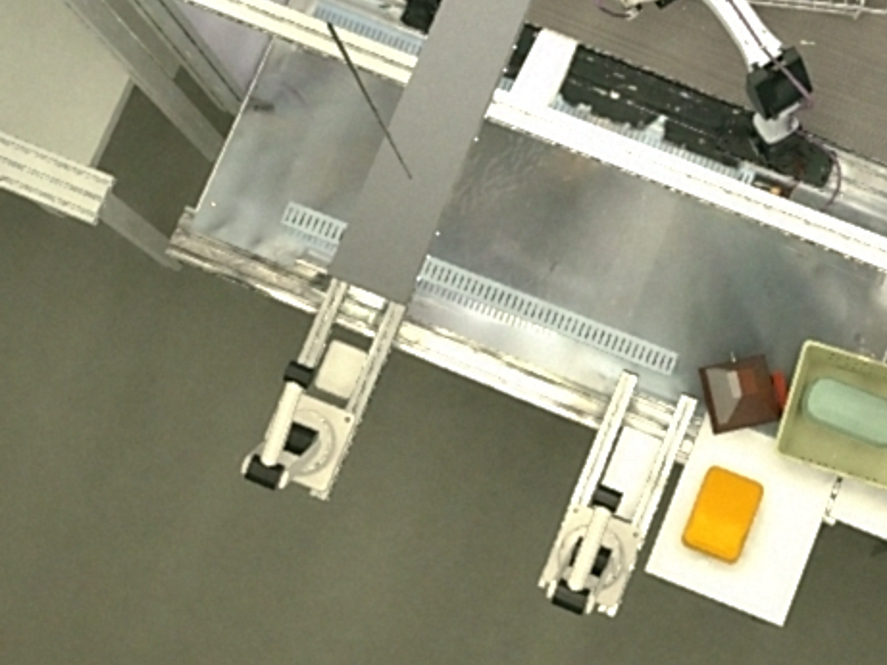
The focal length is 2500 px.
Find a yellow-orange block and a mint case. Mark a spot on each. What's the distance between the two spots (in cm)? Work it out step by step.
Yellow-orange block: pixel (712, 531), depth ≈ 416.3 cm
Mint case: pixel (824, 404), depth ≈ 419.4 cm
Offset in the image plane ≈ 28.0 cm
Depth offset = 419.4 - 416.3 = 3.1 cm
Total distance = √(offset in the image plane² + depth offset²) = √(28.0² + 3.1²) = 28.2 cm
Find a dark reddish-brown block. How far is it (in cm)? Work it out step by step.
Location: (747, 393)
Opposite edges: (731, 359), (746, 428)
Apparent size = √((746 - 731)² + (428 - 359)²) = 71 px
Actual size ≈ 12.2 cm
Depth = focal length · actual size / apparent size = 2500 · 12.2 / 71 = 429.6 cm
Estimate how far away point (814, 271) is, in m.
4.334
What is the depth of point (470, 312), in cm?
433.0
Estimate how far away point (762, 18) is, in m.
4.444
